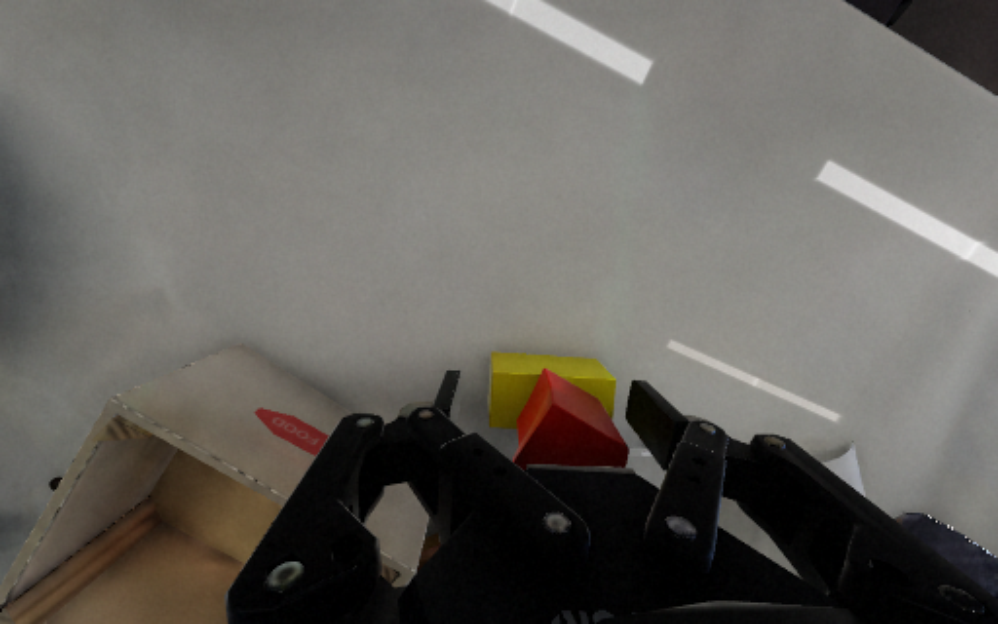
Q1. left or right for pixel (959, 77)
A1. right

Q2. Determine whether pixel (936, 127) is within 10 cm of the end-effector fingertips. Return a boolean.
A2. false

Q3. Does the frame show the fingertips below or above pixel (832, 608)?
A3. above

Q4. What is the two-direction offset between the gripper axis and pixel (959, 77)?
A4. 0.196 m to the right; 0.146 m up

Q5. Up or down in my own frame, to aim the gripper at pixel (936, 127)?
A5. up

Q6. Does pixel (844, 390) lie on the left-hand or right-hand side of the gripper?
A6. right

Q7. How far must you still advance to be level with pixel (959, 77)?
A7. 0.018 m

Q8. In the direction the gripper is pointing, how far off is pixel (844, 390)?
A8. 0.016 m

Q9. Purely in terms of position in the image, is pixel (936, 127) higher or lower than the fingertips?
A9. higher

